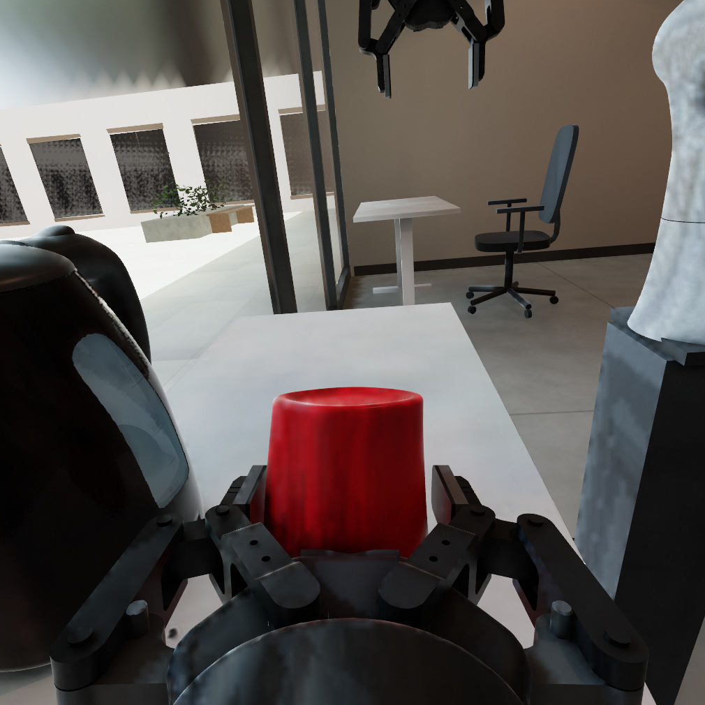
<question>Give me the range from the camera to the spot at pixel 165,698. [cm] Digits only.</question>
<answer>10</answer>
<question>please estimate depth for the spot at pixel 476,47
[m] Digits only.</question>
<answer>0.44</answer>
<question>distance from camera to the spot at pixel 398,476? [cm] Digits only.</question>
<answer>16</answer>
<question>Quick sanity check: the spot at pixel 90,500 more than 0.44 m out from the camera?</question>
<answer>No</answer>
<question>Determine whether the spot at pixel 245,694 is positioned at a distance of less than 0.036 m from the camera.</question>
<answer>No</answer>
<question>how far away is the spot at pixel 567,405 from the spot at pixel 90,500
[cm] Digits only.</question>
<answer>187</answer>
